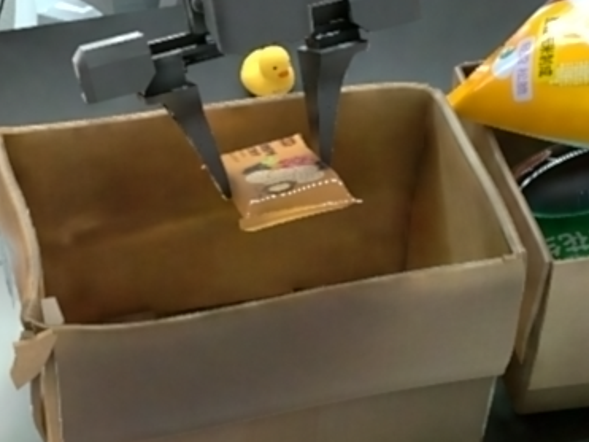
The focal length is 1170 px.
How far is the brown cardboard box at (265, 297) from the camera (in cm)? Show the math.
True span ≈ 27.0 cm
Edges: (20, 334), (526, 259)
Apparent span = √((526 - 20)² + (334 - 259)²) = 512 px
Distance = focal length × true span / apparent span = 1170 × 27.0 / 512 = 61.7 cm
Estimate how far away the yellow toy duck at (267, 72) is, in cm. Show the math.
True span ≈ 4.6 cm
Edges: (243, 80), (290, 66)
Apparent span = √((290 - 243)² + (80 - 66)²) = 49 px
Distance = focal length × true span / apparent span = 1170 × 4.6 / 49 = 109.8 cm
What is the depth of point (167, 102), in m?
0.619
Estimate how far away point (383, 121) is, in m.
0.760
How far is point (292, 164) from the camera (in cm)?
66.0
